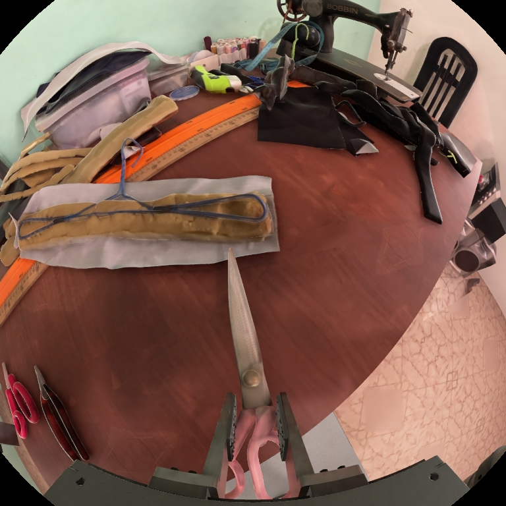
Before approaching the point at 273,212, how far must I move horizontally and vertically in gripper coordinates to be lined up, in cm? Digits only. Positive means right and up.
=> 2.1, 15.3
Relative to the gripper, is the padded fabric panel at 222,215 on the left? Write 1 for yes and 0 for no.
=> 1
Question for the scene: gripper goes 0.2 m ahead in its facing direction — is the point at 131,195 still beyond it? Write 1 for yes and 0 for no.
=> 0
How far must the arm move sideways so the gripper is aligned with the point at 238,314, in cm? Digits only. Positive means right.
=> -1.3
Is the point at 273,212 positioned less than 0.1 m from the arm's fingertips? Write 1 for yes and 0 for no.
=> 0
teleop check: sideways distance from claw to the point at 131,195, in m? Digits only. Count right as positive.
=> -0.173
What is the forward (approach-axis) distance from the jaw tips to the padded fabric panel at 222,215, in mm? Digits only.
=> 99
